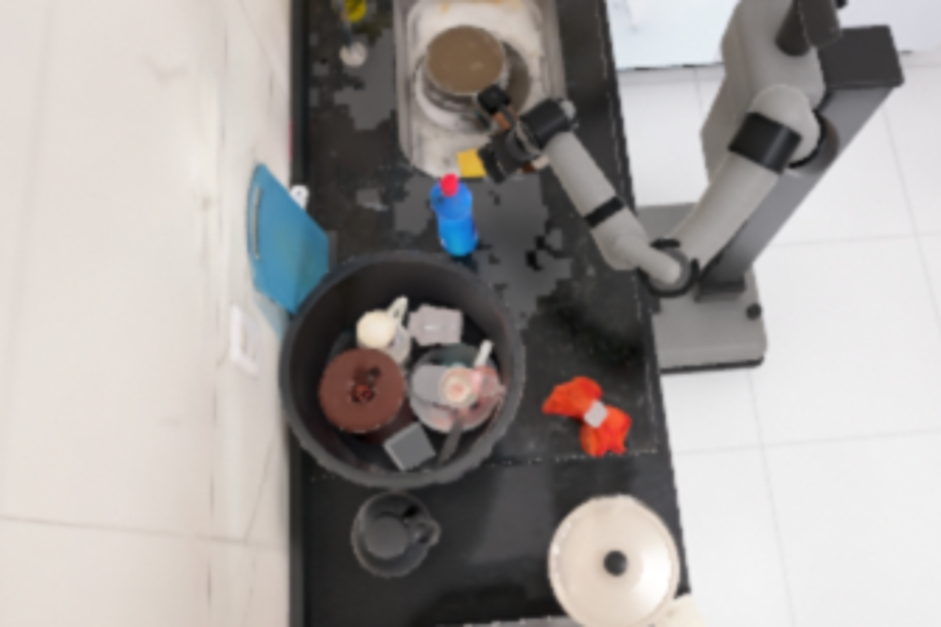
[request] will need to grip the cream pot lid at column 630, row 583, how wide is it
Report lengths in meters.
[reply] roughly 0.19 m
[request] How broad is the reddish-brown funnel-shaped container at column 366, row 403 (meters)?
[reply] Something like 0.13 m.
[request] Estimate the distance from the camera to the orange cloth. Report lengths in meters.
[reply] It's about 1.38 m away.
[request] Give me the width of the dark grey jug at column 422, row 529, please. Report lengths in meters.
[reply] My estimate is 0.12 m.
[request] I want to know how far the cream pot lid at column 630, row 583 is from the saucepan at column 464, row 60. Report lengths in meters.
[reply] Around 1.11 m, point to point.
